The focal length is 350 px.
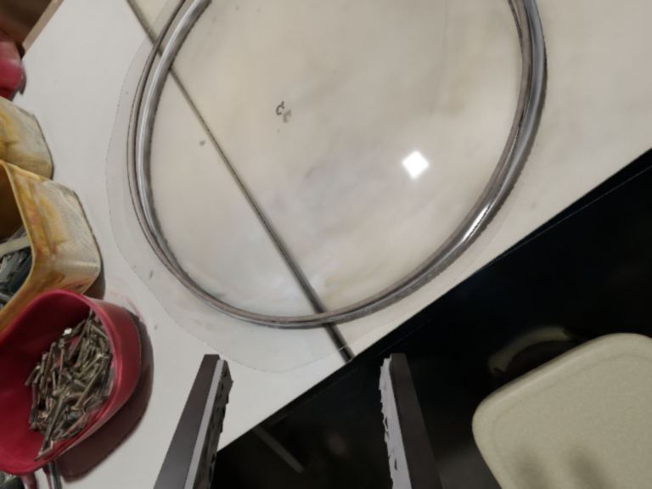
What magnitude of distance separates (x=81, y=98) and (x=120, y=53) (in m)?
0.08

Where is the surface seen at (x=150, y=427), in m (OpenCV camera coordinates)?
(-0.178, 0.186, 0.359)

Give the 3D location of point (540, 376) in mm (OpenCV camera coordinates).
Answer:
(318, 196, 523)

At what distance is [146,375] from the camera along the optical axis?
1.215ft

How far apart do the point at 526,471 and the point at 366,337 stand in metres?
0.44

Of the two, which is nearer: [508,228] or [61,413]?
[508,228]

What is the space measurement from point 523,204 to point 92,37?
22.74 inches

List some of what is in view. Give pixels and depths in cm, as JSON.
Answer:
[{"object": "red bin", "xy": [64, 306], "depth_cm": 38.1}]

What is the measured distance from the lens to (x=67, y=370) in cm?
38.0

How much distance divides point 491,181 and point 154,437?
0.39 metres

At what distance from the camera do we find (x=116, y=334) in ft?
1.12

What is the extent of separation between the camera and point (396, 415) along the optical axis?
0.10 meters

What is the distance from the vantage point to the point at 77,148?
46.8 cm

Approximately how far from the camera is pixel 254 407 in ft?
1.03

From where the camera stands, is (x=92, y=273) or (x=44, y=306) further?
(x=92, y=273)

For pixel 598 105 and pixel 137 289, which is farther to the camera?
pixel 137 289

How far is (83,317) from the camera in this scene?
40.6cm

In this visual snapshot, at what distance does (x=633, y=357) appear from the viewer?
484 mm
